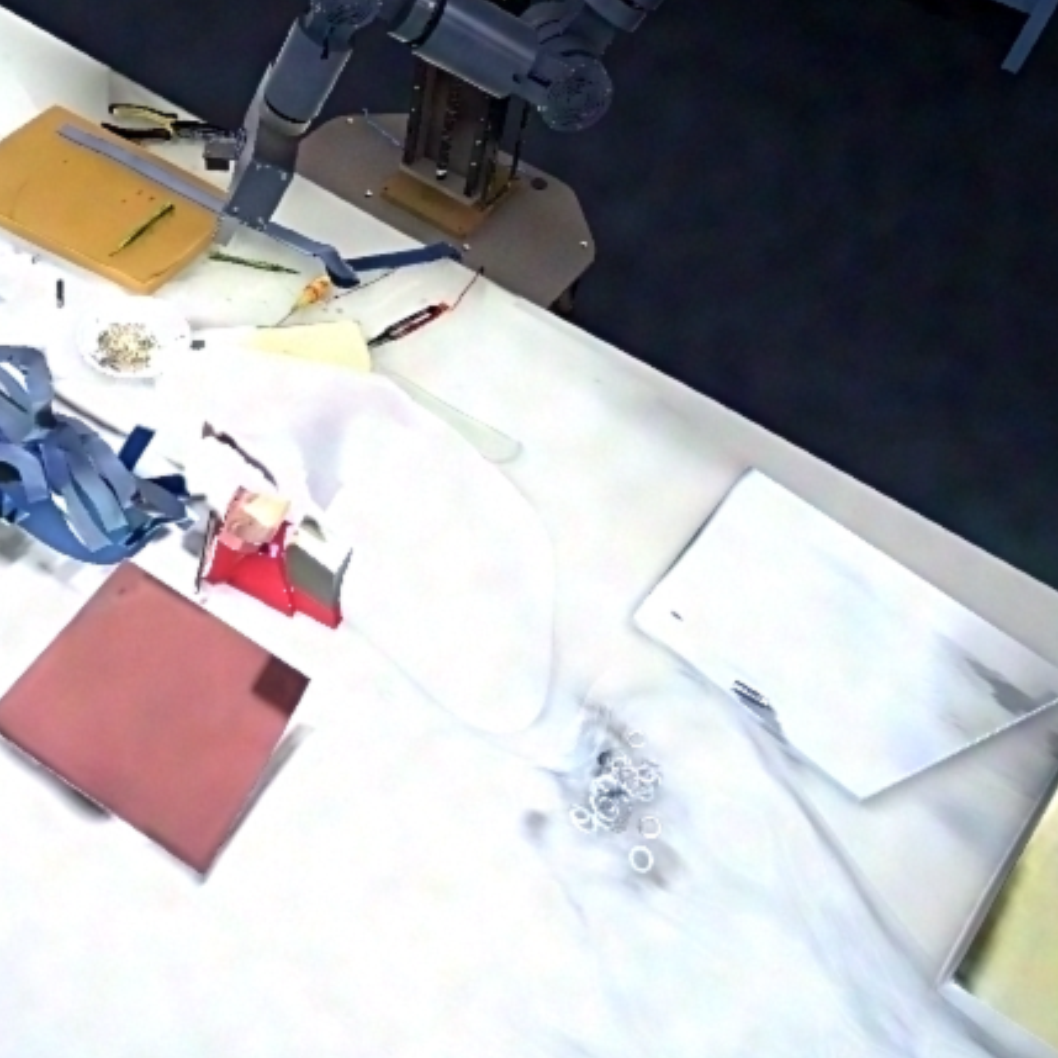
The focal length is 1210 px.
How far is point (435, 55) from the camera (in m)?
1.128
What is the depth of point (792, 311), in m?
2.487
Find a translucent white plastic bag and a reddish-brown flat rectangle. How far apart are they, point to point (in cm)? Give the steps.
Translucent white plastic bag: pixel (459, 570), depth ≈ 104.9 cm
Reddish-brown flat rectangle: pixel (166, 696), depth ≈ 99.3 cm
Difference across the image ≈ 26.4 cm
Depth difference = 104.9 − 99.3 = 5.6 cm
Straight-line distance = √(difference across the image² + depth difference²) = √(26.4² + 5.6²) = 27.0 cm
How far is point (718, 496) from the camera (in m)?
1.171
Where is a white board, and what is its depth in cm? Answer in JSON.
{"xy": [854, 659], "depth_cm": 105.8}
